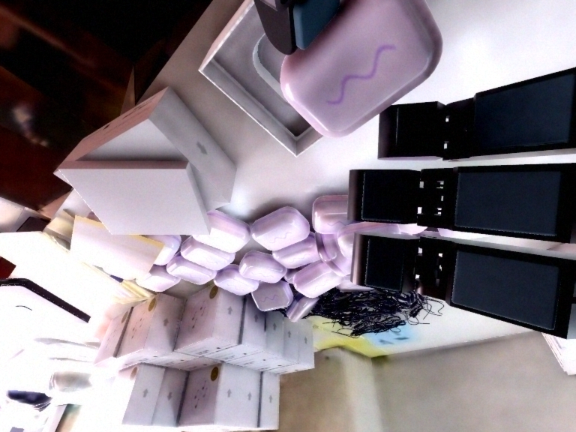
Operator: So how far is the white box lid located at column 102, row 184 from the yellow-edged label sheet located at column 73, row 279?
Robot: 31.2 centimeters
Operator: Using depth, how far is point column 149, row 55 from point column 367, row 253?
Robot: 83.0 centimeters
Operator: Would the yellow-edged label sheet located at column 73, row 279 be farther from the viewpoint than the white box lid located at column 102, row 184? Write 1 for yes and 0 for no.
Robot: 1
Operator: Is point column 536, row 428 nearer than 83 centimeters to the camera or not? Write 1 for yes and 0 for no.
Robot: 1
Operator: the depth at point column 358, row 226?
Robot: 27.3 centimeters
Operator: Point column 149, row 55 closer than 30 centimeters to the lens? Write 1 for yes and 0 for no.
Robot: 0
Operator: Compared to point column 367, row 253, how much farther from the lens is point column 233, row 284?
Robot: 26.7 centimeters
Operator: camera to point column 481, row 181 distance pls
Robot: 10.3 centimeters
